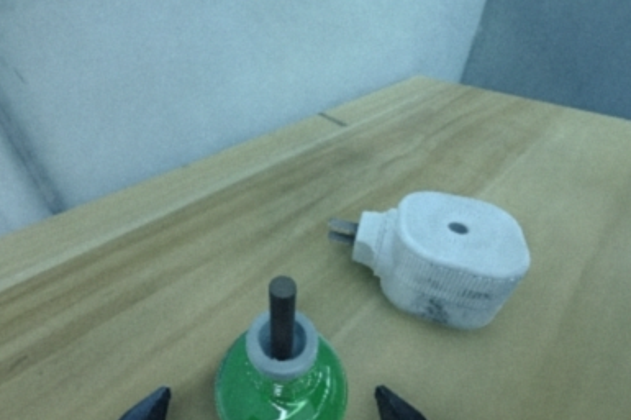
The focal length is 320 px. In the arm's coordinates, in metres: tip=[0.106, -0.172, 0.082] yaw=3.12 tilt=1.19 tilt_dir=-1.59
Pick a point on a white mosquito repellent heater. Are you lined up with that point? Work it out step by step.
White mosquito repellent heater: at (428, 233)
Going straight down, the gripper lands at: (278, 416)
Error right in the picture: about 0.068 m
Error up in the picture: about 0.059 m
Picture right, in the arm's axes = (cos(yaw), sin(yaw)) = (cos(3.12), sin(3.12)) = (-1.000, 0.022)
Picture up, in the arm's axes = (-sin(yaw), cos(yaw)) = (-0.022, -1.000)
Move = error right * picture right + error up * picture up = 0.068 * (-1.000, 0.022) + 0.059 * (-0.022, -1.000) = (-0.069, -0.058) m
Goal = tip + move = (0.106, -0.172) + (-0.069, -0.058) = (0.037, -0.230) m
Distance to move = sqrt((-0.069)^2 + (-0.058)^2) = 0.090 m
Lined up (within 0.02 m)? 0.090 >= 0.02, so no
